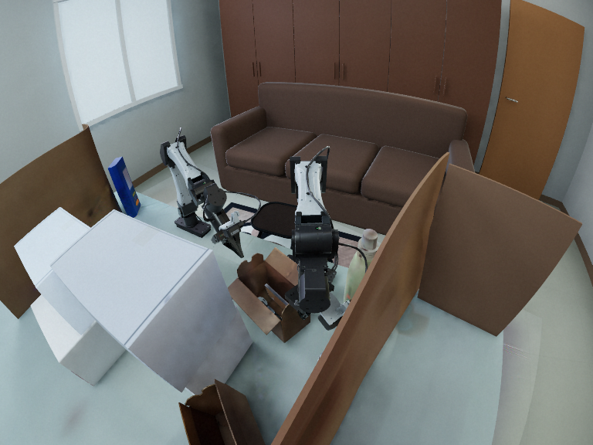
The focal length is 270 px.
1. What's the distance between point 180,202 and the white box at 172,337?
76.0cm
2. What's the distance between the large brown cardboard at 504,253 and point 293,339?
66.0cm
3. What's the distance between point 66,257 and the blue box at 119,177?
85.2cm
